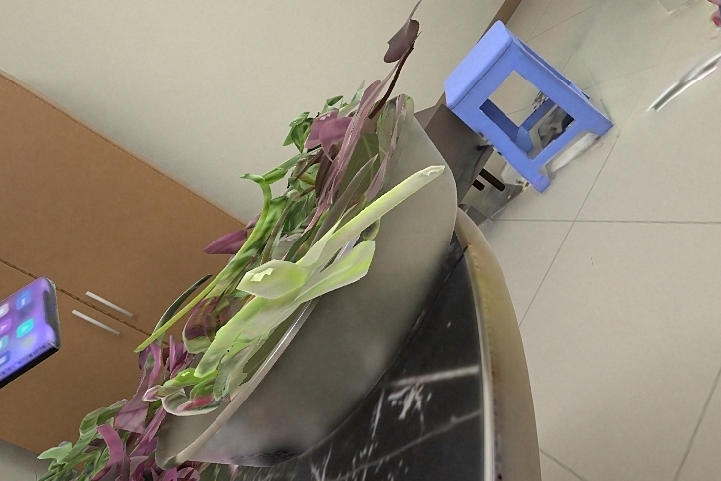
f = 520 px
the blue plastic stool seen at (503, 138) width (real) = 0.46 meters
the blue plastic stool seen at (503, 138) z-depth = 1.70 meters
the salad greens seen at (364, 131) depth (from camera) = 0.25 meters
